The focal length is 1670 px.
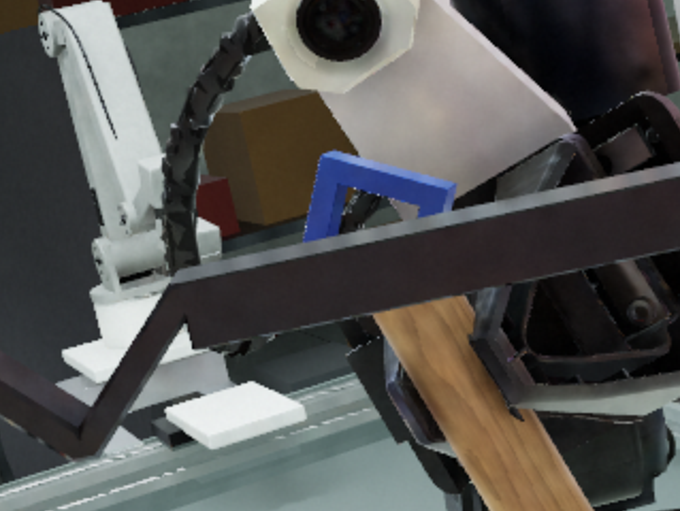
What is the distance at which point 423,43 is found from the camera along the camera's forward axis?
1.348ft

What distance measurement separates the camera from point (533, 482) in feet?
1.108

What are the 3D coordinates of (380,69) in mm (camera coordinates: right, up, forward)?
(10, 46, 415)

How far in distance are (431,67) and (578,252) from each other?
235 mm

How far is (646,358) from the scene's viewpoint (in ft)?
1.241

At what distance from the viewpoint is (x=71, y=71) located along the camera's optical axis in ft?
4.594

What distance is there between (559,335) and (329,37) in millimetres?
93

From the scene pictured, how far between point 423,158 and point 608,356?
0.087 metres

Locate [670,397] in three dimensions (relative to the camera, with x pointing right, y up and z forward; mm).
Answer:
(77, -33, 389)

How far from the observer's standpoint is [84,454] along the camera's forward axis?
0.190m

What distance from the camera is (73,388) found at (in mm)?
1421

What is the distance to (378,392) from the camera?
43.2 centimetres

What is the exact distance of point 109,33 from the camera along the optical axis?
1.362 m

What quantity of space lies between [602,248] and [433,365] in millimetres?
157

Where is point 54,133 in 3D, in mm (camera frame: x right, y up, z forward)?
(-313, 134, 1828)

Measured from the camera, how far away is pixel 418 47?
1.350ft

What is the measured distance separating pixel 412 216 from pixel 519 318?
94 mm
